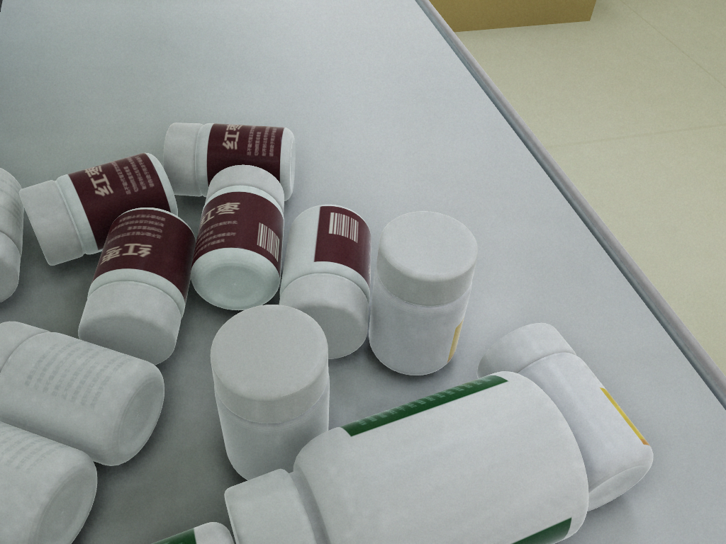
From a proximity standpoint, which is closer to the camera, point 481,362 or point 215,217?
point 481,362

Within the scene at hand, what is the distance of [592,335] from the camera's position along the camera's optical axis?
0.843 ft

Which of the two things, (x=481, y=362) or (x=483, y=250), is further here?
(x=483, y=250)

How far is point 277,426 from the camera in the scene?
6.99 inches

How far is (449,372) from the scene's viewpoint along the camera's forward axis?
0.241m

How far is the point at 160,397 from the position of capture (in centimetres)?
21.3

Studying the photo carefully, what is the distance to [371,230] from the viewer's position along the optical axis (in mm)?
292

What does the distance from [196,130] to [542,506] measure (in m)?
0.204

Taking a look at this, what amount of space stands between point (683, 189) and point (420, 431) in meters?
1.644

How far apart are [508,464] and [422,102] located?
0.249 m

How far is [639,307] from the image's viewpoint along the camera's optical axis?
26.8 cm

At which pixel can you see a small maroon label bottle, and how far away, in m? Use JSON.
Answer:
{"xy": [247, 252], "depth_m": 0.234}

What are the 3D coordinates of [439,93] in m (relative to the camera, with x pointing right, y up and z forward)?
(0.044, 0.103, 0.375)

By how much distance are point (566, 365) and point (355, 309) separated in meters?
0.070

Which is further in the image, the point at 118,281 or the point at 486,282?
the point at 486,282

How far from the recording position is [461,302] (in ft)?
0.701

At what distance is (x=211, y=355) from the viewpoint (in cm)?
17.5

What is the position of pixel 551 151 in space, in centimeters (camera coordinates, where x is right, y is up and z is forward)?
(48.6, 30.9, 168.2)
